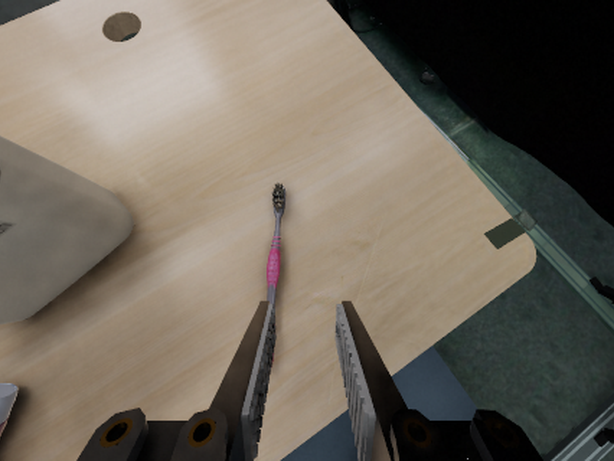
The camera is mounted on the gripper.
What about the surface at (296, 114), within 3.9 inches of the jaw tips?
nope
Along the direction of approach, how far does the pink toothbrush @ (271, 265) lie ahead of the tips? Roughly is fine.
approx. 4 inches
the 3d offset from hand to the surface at (336, 409) in hand frame
Roughly is fine.
right by 1 inch / down by 5 inches / forward by 2 inches
